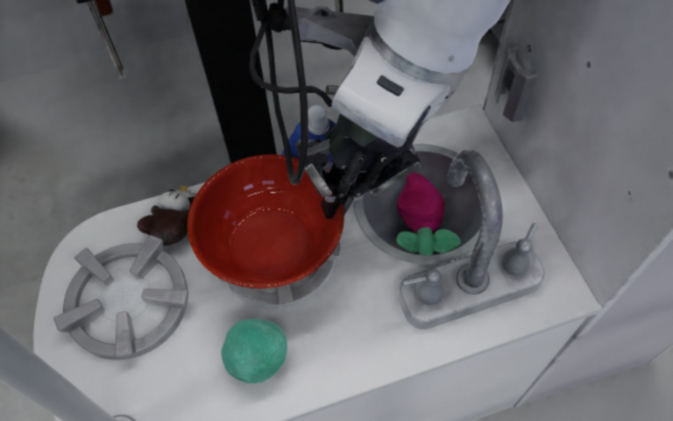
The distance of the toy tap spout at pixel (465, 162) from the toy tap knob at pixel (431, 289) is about 14cm.
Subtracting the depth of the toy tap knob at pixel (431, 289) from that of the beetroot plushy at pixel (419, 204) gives 13cm.
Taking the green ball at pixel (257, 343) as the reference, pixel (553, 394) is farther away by 45cm.
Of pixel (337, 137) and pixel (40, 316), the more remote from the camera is pixel (40, 316).
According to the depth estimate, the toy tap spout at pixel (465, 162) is 59cm from the camera.
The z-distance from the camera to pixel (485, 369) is 76cm.
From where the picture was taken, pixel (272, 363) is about 61cm away.
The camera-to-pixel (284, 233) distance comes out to 70cm.
